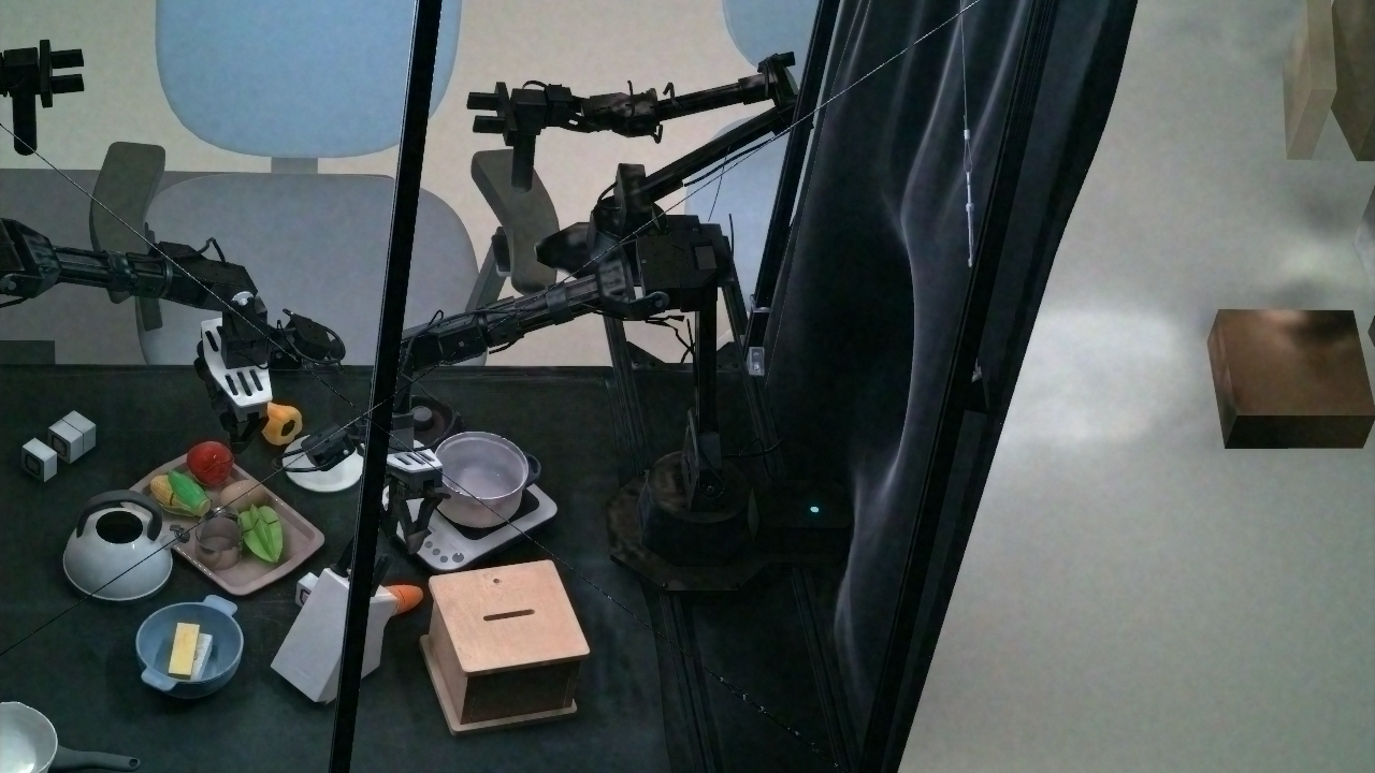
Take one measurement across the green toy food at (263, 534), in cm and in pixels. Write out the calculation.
True size ~ 7.3 cm
Endpoints: (250, 508), (277, 561)
Size in pixels = sqrt((277 - 250)**2 + (561 - 508)**2) = 59 px
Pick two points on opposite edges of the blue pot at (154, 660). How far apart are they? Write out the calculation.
True size ~ 12.2 cm
Endpoints: (137, 659), (242, 638)
Size in pixels = sqrt((242 - 137)**2 + (659 - 638)**2) = 107 px
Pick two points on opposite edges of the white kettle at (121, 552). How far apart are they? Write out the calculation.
True size ~ 13.8 cm
Endpoints: (96, 602), (149, 497)
Size in pixels = sqrt((149 - 96)**2 + (602 - 497)**2) = 118 px
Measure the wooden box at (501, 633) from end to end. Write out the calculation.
True size ~ 18.2 cm
Endpoints: (491, 568), (517, 726)
Size in pixels = sqrt((517 - 491)**2 + (726 - 568)**2) = 160 px
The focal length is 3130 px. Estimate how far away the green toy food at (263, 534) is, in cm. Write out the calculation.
Depth = focal length * true size / size in pixels = 3130 * 7.3 / 59 = 387.3 cm
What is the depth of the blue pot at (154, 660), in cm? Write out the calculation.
Depth = focal length * true size / size in pixels = 3130 * 12.2 / 107 = 356.9 cm
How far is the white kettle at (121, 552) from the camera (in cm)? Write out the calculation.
Depth = focal length * true size / size in pixels = 3130 * 13.8 / 118 = 366.1 cm
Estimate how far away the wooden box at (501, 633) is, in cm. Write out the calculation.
Depth = focal length * true size / size in pixels = 3130 * 18.2 / 160 = 356.0 cm
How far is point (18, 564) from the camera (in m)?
3.609
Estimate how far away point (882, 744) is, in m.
3.424
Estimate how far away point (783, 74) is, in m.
4.001
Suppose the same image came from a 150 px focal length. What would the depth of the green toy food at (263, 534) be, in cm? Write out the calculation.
Depth = focal length * true size / size in pixels = 150 * 7.3 / 59 = 18.6 cm
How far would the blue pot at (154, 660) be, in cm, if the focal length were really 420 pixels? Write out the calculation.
Depth = focal length * true size / size in pixels = 420 * 12.2 / 107 = 47.9 cm
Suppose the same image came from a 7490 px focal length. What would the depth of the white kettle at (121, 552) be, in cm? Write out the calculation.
Depth = focal length * true size / size in pixels = 7490 * 13.8 / 118 = 875.9 cm
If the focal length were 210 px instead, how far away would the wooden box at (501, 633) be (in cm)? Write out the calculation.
Depth = focal length * true size / size in pixels = 210 * 18.2 / 160 = 23.9 cm
